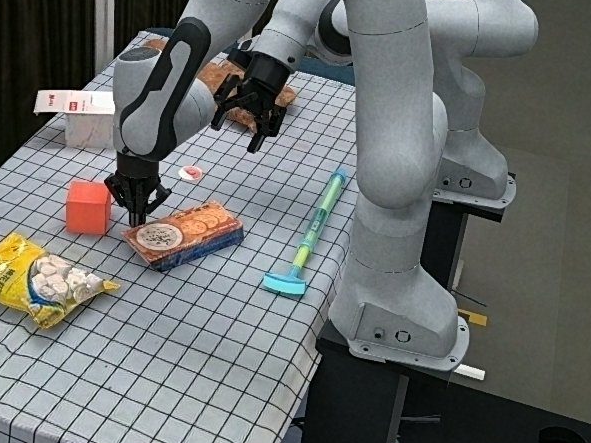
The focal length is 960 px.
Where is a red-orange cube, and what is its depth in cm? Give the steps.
Pixel: (85, 202)
Opposite edges: (87, 232), (89, 182)
Size in the image = √((89 − 87)² + (232 − 182)²) = 50 px
Real size ≈ 9.3 cm
Distance = focal length × real size / size in the image = 960 × 9.3 / 50 = 178.6 cm
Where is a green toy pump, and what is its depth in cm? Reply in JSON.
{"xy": [331, 190], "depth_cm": 187.4}
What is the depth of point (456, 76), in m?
1.809
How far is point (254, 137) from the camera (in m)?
1.769
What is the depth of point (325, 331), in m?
1.531
